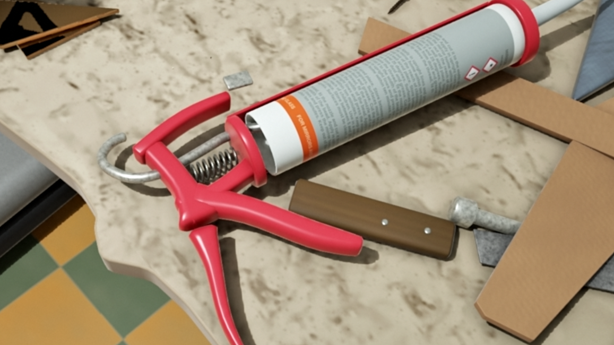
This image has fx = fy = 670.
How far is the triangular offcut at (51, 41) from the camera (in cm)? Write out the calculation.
Physical size ≈ 5.4 cm
Edges: (21, 52), (88, 30)
Apparent size = sqrt((88 - 21)^2 + (52 - 30)^2) = 71 px
Depth = focal length * physical size / apparent size = 670 * 5.4 / 71 = 51.0 cm
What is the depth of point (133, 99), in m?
0.51
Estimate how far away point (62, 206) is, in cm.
139.4
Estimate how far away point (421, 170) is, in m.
0.50
